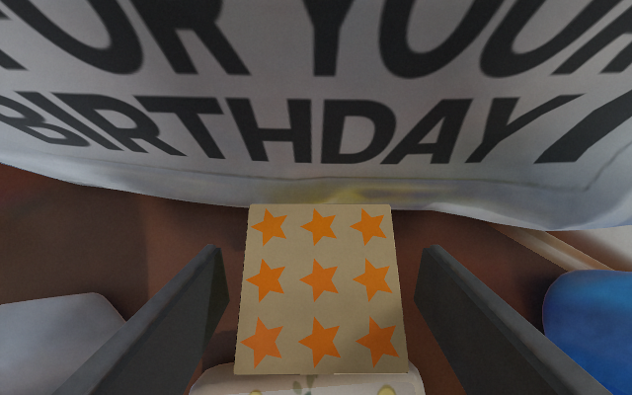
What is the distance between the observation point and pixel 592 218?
0.292 feet

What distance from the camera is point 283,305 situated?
0.068 metres

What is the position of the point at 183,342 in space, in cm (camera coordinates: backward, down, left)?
(-6.1, 4.3, 4.0)

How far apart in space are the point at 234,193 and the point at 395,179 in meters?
0.072

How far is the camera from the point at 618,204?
8.4cm

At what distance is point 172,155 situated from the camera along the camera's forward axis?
0.232ft

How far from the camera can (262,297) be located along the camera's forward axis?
0.069 meters

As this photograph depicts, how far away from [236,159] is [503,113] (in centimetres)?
7.9

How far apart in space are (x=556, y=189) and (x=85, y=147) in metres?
0.174

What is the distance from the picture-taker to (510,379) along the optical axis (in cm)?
4.7

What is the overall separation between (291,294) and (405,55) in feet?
0.236

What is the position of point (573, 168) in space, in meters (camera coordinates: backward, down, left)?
(-0.074, -0.011, -0.093)

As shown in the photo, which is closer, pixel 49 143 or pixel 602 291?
pixel 49 143

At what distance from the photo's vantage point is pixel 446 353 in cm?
7.0

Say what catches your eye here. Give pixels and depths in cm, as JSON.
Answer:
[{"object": "small patterned cube", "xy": [296, 283], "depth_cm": 7.0}]

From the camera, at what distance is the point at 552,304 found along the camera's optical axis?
107 mm

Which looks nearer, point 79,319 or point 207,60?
point 207,60

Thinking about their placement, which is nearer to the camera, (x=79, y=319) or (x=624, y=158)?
(x=624, y=158)
